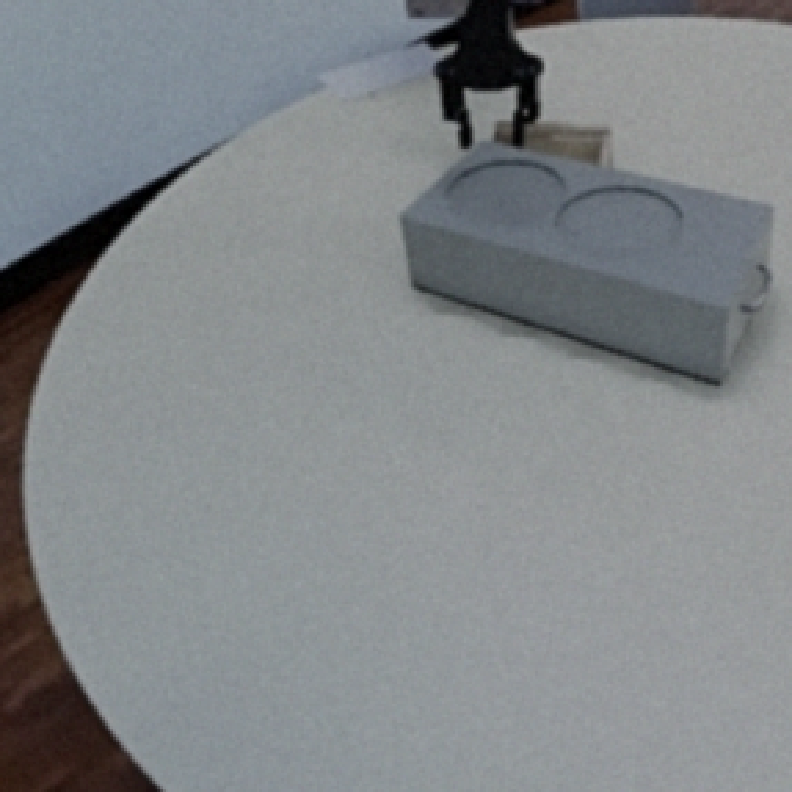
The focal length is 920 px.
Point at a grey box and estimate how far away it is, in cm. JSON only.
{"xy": [531, 266], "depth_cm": 61.6}
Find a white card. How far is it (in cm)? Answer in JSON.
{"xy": [387, 70], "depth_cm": 105.0}
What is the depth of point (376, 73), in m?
1.05
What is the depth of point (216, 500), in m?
0.56
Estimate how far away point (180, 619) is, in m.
0.49
